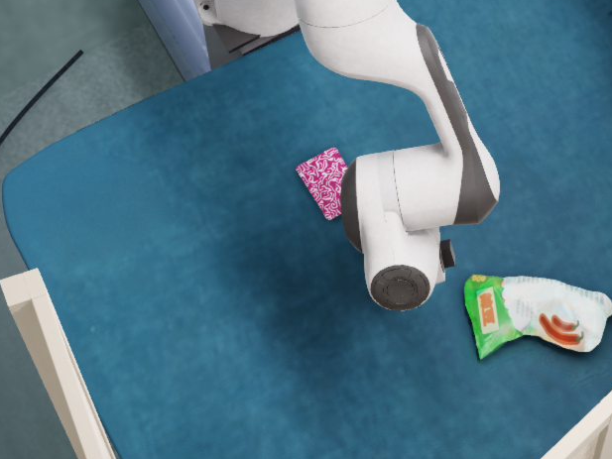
Judge whether the cream panel at pixel (44, 330) lies more than 3 feet away from the camera. Answer: Yep.
In this picture, how far from the camera is point (569, 229)? A rough figure will do. Say it as you would aloud. Answer: Eleven feet.
Roughly how far is the cream panel at pixel (44, 330) from point (540, 384) in the actual scene? A rough figure will do. Say it as you would aloud. Answer: Four feet.
farther from camera: point (60, 167) or point (183, 52)? Answer: Point (183, 52).
Give the depth of point (540, 384) relative to the camera. A rough figure will do. Say it as you would aloud. Answer: Eleven feet.
For point (563, 7) and point (61, 411), which is farther from the camera? Answer: Point (563, 7).
what depth is point (226, 23) at
A rough figure will do. Say it as you would aloud. Answer: Eleven feet.
